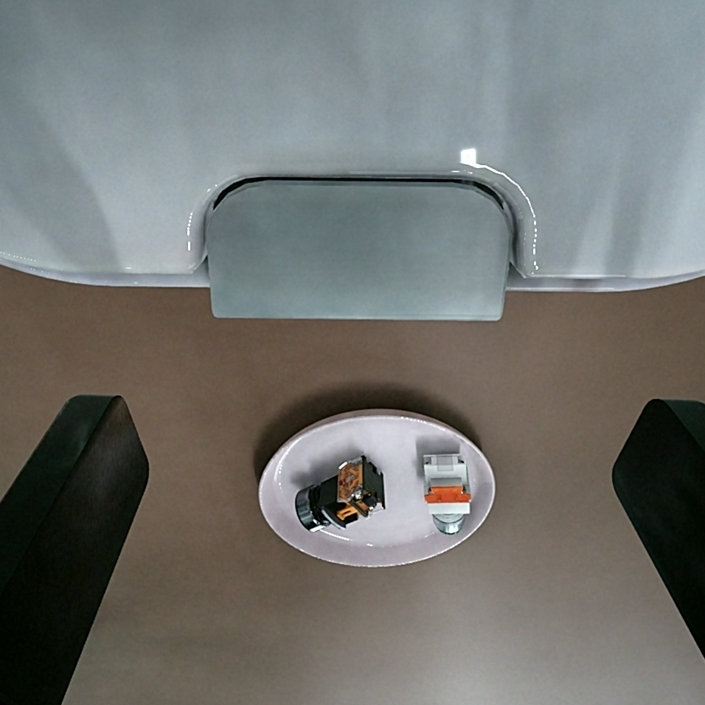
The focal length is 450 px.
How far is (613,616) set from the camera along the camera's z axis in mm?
519

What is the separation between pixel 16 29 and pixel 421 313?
0.09 meters

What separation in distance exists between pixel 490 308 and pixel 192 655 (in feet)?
2.17

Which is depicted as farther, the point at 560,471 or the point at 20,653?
the point at 560,471

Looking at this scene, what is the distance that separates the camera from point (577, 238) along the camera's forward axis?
0.299 ft

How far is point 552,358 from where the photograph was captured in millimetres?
308

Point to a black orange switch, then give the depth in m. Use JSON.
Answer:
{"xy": [359, 497], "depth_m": 0.334}

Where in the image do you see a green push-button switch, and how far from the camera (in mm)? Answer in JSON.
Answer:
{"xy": [445, 474], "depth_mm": 338}

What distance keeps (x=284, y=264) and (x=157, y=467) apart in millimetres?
331

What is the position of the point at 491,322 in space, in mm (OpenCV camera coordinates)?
(89, -19, 292)

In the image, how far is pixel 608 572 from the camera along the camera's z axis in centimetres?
46.5

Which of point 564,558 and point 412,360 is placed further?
point 564,558

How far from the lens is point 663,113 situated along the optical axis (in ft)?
0.26

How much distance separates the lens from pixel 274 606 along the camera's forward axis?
19.81 inches

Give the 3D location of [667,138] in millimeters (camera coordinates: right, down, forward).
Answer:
(56, -38, 81)

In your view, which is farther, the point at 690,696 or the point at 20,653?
the point at 690,696

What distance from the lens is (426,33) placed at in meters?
0.07

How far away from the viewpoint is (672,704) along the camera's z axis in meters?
0.67

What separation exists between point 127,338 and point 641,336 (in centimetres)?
33.7
